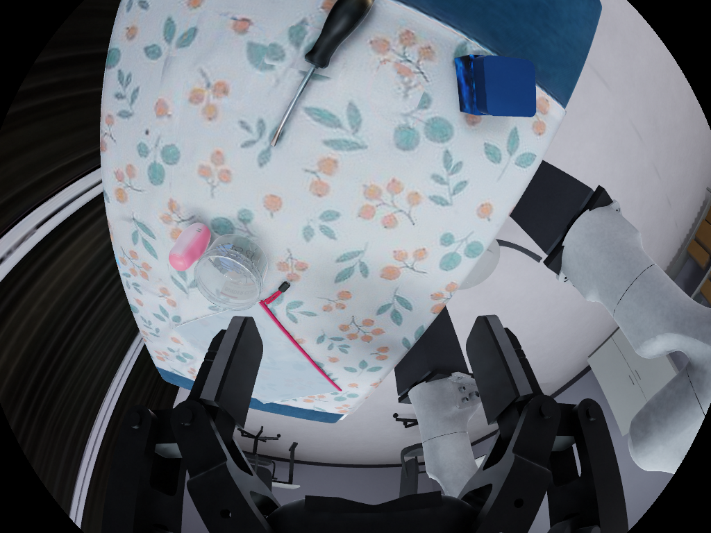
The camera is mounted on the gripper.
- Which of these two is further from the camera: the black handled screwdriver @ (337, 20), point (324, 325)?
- point (324, 325)
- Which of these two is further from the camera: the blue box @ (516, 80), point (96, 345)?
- point (96, 345)
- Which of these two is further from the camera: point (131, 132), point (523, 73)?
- point (131, 132)
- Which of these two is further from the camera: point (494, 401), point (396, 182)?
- point (396, 182)
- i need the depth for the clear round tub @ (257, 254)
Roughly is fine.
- 32 cm
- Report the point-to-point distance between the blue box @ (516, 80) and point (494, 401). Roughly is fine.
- 25 cm
